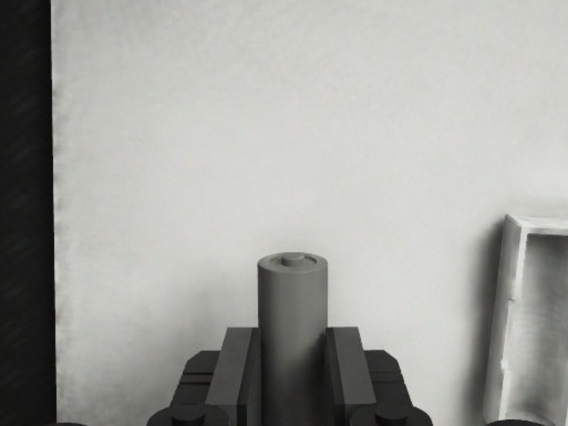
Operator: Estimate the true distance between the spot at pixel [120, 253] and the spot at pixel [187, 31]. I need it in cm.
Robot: 5.6
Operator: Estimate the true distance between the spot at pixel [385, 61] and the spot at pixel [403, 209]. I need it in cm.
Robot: 3.6
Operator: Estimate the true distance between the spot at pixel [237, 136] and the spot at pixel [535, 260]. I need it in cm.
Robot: 8.0
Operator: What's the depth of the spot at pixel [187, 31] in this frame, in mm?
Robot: 180
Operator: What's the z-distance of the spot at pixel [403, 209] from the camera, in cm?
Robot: 18.8
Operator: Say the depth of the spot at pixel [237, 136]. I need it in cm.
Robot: 18.5
